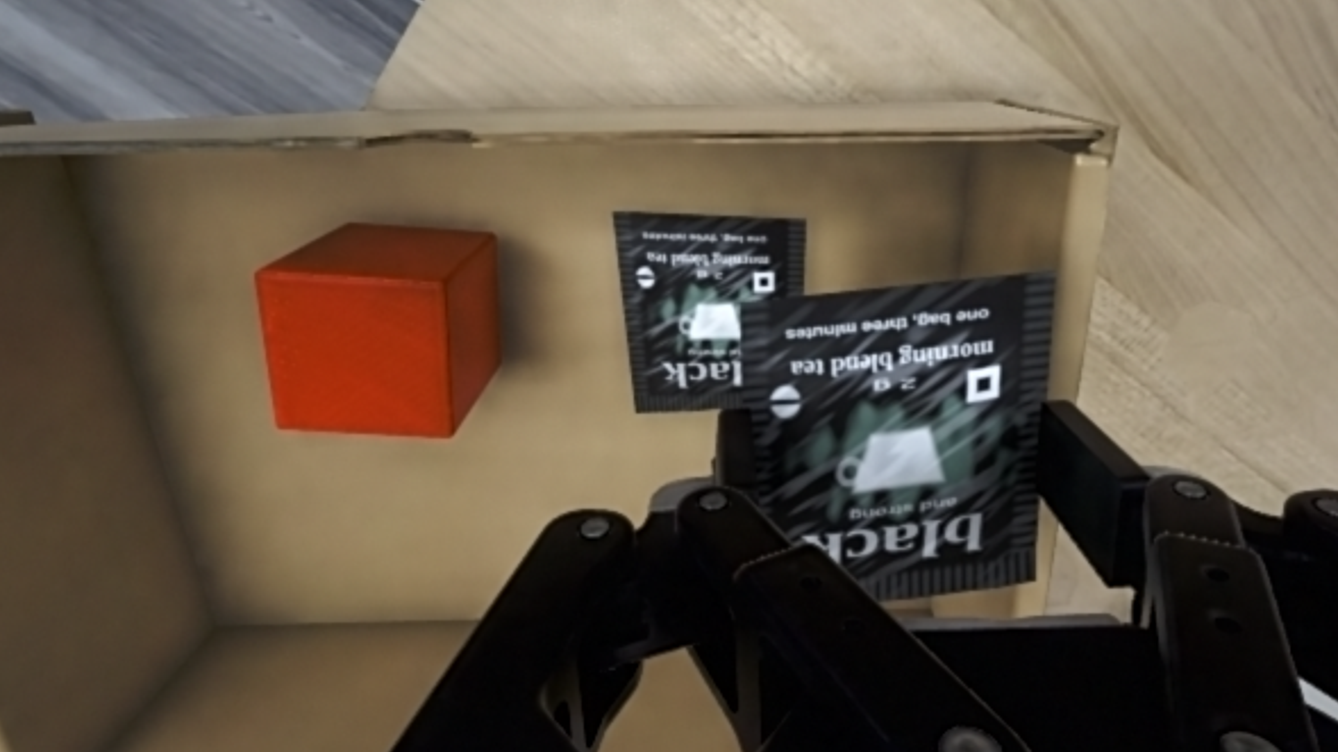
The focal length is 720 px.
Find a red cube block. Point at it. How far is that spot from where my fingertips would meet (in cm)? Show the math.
Where the fingertips would meet: pixel (889, 435), depth ≈ 16.7 cm
Red cube block: pixel (364, 341), depth ≈ 20.3 cm
Forward = object depth - fingertip depth = 20.3 - 16.7 = 3.6 cm
Right of the fingertips ≈ -14.1 cm
Down from the fingertips ≈ -1.8 cm
Total distance = √(forward² + right² + down²) = √(3.6² + (-14.1)² + (-1.8)²) = 14.7 cm
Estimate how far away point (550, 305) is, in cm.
25.7
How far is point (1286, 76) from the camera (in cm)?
23.9
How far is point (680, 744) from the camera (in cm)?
24.8
